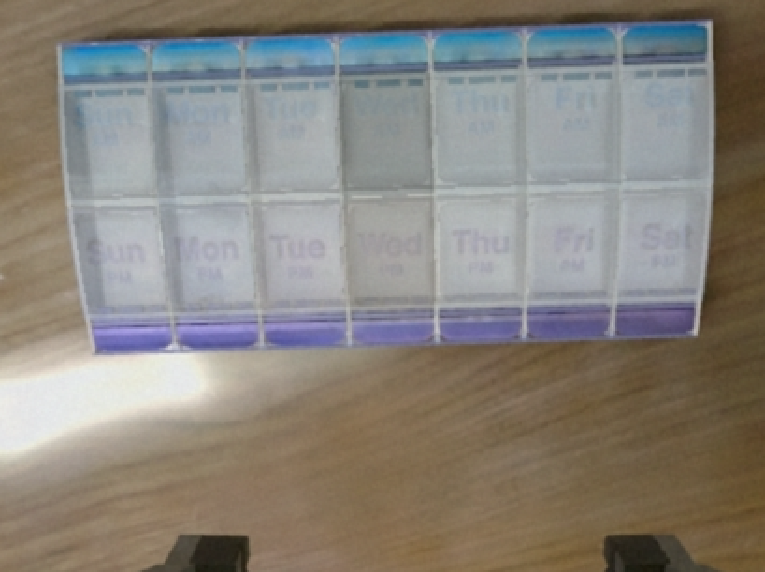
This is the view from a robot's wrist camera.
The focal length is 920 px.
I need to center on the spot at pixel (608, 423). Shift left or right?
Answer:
right
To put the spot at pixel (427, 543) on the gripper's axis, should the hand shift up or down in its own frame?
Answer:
down
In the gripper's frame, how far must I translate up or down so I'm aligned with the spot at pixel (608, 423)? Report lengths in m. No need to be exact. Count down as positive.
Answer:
0.02
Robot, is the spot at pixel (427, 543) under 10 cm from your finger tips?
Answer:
Nope
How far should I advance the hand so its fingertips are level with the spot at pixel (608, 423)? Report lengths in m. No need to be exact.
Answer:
0.16
